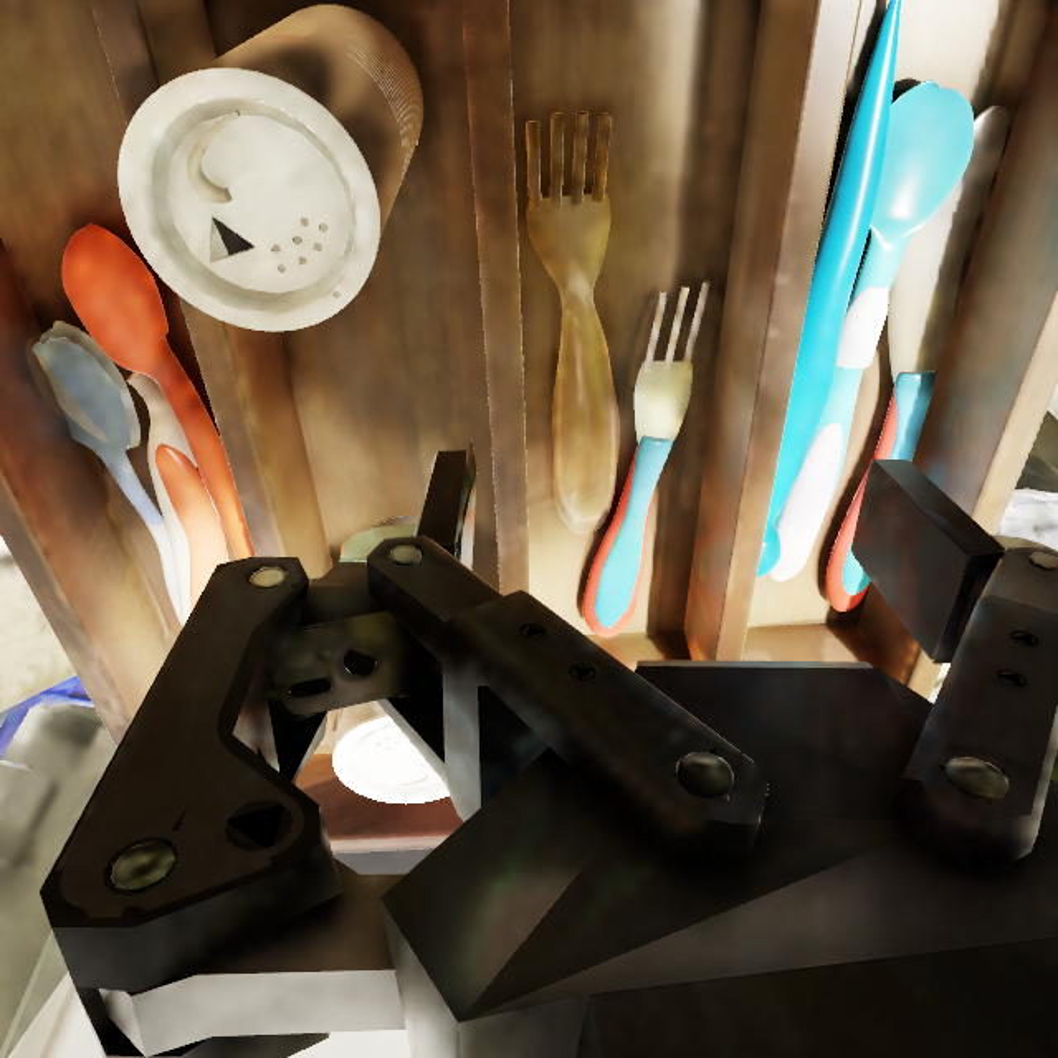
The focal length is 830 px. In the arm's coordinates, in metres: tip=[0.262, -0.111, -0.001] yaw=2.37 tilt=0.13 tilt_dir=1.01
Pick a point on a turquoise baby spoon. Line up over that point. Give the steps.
Turquoise baby spoon: pixel (911, 152)
Where the gripper would land: (612, 317)
Error right in the image ≈ 0.073 m
Error up in the image ≈ 0.048 m
Image right, in the arm's axes = (cos(yaw), sin(yaw)) = (cos(2.37), sin(2.37)) = (-0.717, 0.697)
Image up, in the arm's axes = (-sin(yaw), cos(yaw)) = (-0.697, -0.717)
Move = error right · image right + error up · image up = 0.073 · (-0.717, 0.697) + 0.048 · (-0.697, -0.717) = (-0.086, 0.016) m
Goal = tip + move = (0.262, -0.111) + (-0.086, 0.016) = (0.176, -0.095) m
Length of the move = √((-0.086)² + 0.016²) = 0.087 m
Lined up already (within 0.02 m)? 0.087 ≥ 0.02, so no
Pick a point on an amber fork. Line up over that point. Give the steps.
Amber fork: pixel (561, 223)
Where the gripper would land: (612, 317)
Error right in the image ≈ -0.017 m
Error up in the image ≈ 0.029 m
Image right, in the arm's axes = (cos(yaw), sin(yaw)) = (cos(2.37), sin(2.37)) = (-0.717, 0.697)
Image up, in the arm's axes = (-sin(yaw), cos(yaw)) = (-0.697, -0.717)
Move = error right · image right + error up · image up = -0.017 · (-0.717, 0.697) + 0.029 · (-0.697, -0.717) = (-0.008, -0.033) m
Goal = tip + move = (0.262, -0.111) + (-0.008, -0.033) = (0.254, -0.144) m
Length of the move = √((-0.008)² + (-0.033)²) = 0.034 m
Lined up already (within 0.02 m)? 0.034 ≥ 0.02, so no
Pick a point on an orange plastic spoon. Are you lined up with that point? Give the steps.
Orange plastic spoon: pixel (119, 313)
Where the gripper would land: (612, 317)
Error right in the image ≈ -0.137 m
Error up in the image ≈ 0.005 m
Image right, in the arm's axes = (cos(yaw), sin(yaw)) = (cos(2.37), sin(2.37)) = (-0.717, 0.697)
Image up, in the arm's axes = (-sin(yaw), cos(yaw)) = (-0.697, -0.717)
Move = error right · image right + error up · image up = -0.137 · (-0.717, 0.697) + 0.005 · (-0.697, -0.717) = (0.095, -0.099) m
Goal = tip + move = (0.262, -0.111) + (0.095, -0.099) = (0.357, -0.210) m
Length of the move = √(0.095² + (-0.099)²) = 0.137 m
Lined up (within 0.02 m)? 0.137 ≥ 0.02, so no
